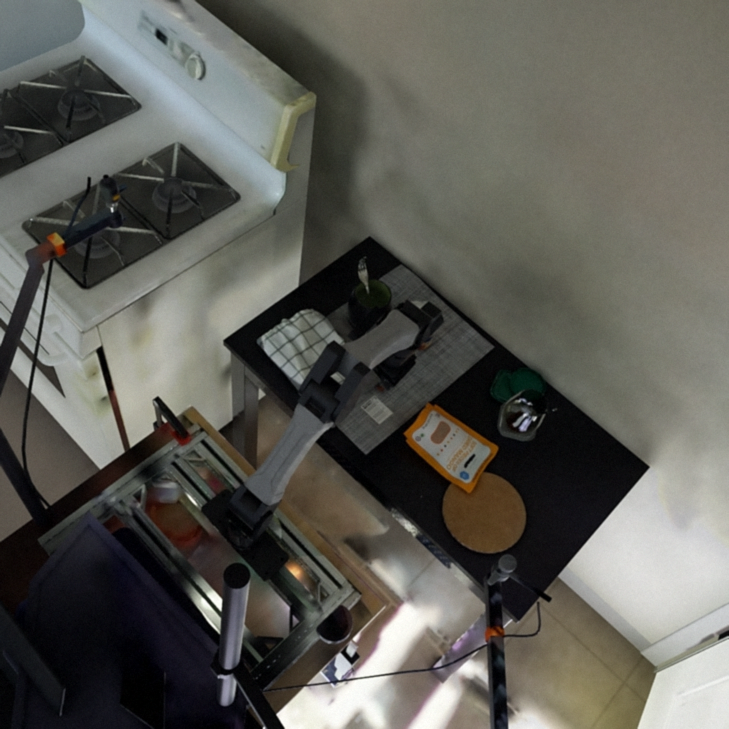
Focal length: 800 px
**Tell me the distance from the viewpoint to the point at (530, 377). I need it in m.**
1.90m

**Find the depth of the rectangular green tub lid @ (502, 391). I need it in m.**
1.88m

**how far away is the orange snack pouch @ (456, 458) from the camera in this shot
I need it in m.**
1.76m

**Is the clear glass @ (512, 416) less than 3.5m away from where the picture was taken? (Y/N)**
Y

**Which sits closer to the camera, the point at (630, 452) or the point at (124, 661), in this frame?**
the point at (124, 661)

